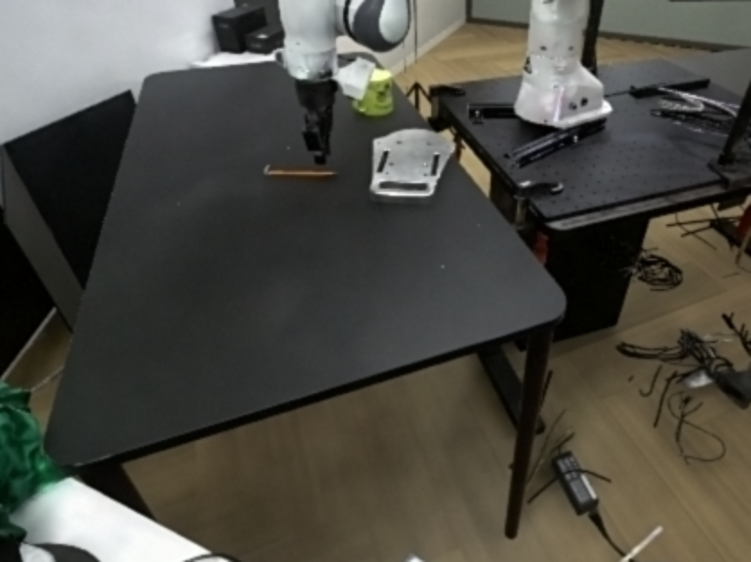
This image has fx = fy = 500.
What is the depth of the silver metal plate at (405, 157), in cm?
104.7
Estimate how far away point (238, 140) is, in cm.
117.8
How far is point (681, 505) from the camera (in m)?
1.252
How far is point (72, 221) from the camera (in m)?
1.633
